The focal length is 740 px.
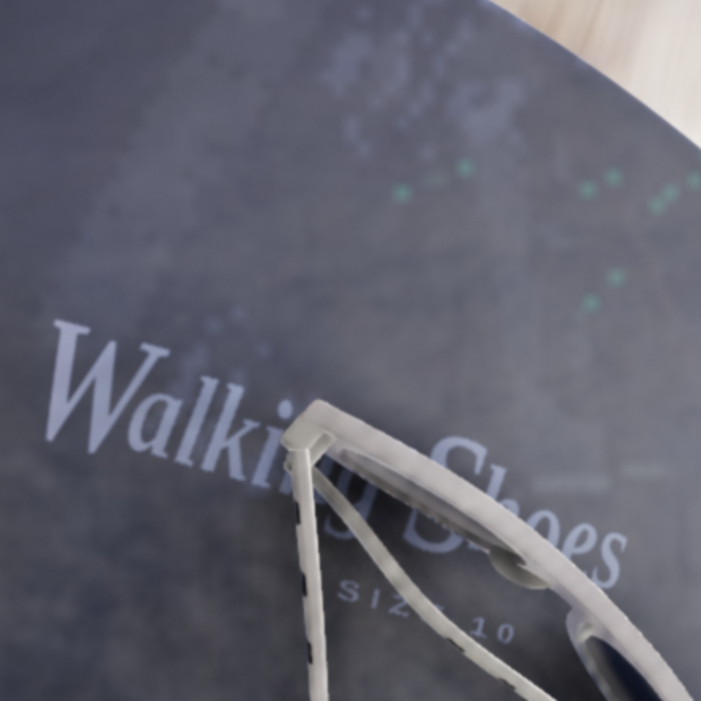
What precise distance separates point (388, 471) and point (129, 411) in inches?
2.23

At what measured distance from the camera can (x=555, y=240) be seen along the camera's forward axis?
179 mm

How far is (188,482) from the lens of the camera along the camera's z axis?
153mm

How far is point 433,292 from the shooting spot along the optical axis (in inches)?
6.72

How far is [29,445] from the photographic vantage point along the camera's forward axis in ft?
0.488

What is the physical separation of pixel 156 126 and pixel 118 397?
0.219 feet

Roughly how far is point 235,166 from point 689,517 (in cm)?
13.9

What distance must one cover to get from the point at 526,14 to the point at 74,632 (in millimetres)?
1052

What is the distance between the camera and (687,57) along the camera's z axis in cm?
102.1

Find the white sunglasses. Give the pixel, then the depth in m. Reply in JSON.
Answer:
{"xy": [602, 646], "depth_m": 0.141}

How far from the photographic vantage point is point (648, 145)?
0.192 m

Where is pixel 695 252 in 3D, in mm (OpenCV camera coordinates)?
(93, -29, 187)

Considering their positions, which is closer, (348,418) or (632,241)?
(348,418)

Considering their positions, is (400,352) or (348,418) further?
(400,352)

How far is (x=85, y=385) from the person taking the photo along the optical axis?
0.154 metres

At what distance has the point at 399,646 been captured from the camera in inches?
5.99

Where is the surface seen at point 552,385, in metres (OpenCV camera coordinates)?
(0.048, 0.007, 0.171)
